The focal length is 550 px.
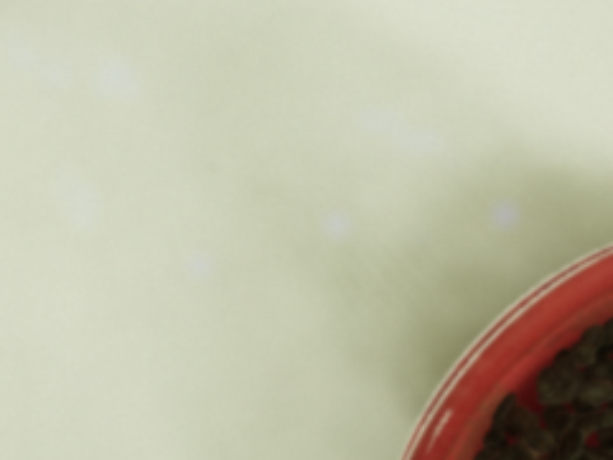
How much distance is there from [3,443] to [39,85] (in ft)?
0.46

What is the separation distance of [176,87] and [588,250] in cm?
14.6

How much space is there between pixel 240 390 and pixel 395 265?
0.212ft

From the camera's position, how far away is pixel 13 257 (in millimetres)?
193

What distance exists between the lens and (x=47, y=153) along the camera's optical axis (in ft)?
0.63

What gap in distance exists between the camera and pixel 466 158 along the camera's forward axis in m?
0.17

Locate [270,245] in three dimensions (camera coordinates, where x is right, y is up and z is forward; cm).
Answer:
(-1.1, -0.5, 17.5)

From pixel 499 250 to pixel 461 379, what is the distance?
2.89 inches

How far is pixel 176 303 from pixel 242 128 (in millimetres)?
61

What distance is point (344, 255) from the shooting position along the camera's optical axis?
17.0 cm

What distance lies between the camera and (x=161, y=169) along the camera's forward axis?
0.598 feet

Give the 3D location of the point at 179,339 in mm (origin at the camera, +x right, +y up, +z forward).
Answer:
(-43, -35, 179)

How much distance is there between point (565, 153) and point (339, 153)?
2.81 inches

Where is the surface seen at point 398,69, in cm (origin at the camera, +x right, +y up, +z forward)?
(2.8, 5.1, 17.0)

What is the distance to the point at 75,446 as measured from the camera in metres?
0.19

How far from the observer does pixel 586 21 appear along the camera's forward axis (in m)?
0.16

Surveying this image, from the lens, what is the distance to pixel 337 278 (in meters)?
0.17

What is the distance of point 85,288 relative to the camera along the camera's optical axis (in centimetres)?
18.6
